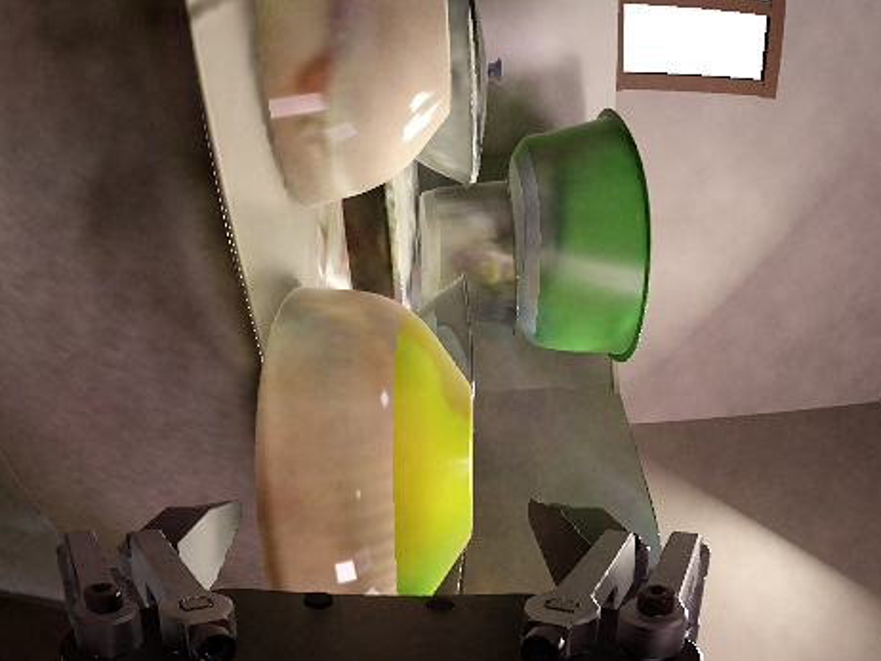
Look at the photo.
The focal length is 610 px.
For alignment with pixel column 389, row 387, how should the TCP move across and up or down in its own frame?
right 0.1 cm, up 3.6 cm

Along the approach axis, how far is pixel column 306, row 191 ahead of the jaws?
5.7 cm

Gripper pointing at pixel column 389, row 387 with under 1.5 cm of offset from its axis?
nope

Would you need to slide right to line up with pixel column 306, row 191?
nope

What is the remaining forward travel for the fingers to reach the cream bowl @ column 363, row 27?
1.3 cm

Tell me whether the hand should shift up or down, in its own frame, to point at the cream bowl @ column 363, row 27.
up

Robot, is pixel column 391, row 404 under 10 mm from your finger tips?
nope

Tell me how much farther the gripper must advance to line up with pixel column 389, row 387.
1.5 cm

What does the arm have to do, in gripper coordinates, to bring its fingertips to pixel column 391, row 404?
right 0.2 cm, up 3.1 cm, forward 1.2 cm

